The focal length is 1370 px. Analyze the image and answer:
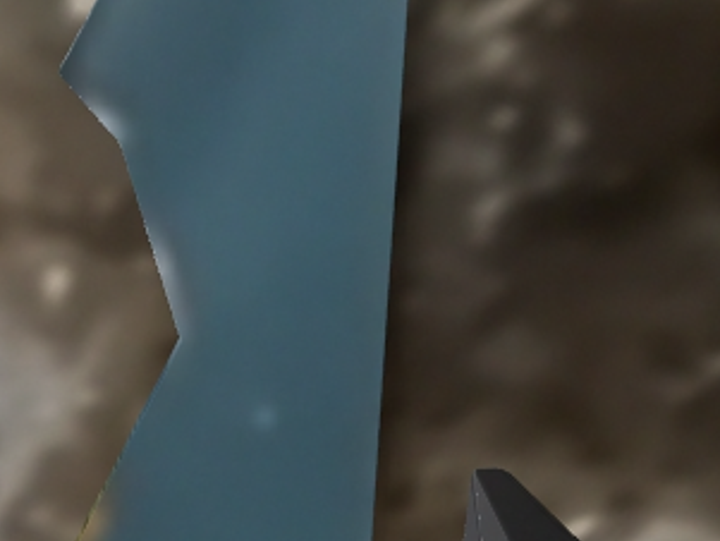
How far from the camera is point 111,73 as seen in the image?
158mm

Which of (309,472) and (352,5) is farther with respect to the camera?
(309,472)

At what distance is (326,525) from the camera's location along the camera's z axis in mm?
198

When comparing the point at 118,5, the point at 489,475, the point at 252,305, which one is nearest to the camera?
the point at 489,475

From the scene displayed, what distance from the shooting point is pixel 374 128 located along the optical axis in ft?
0.541

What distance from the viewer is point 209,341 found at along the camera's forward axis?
0.589 ft

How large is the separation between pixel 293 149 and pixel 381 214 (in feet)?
0.047

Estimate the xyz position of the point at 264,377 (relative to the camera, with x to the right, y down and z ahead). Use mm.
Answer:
(-13, 14, 183)

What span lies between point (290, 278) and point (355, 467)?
0.032m

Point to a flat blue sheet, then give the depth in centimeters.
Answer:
(300, 3), 15.6 centimeters

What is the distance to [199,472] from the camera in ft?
0.627

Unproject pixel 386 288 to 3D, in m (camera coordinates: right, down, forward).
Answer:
(0.003, 0.002, 0.177)

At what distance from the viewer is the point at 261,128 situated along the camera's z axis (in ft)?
0.537

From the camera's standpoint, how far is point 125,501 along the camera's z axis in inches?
7.59

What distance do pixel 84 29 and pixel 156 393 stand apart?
0.053 meters

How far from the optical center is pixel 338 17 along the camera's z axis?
157mm
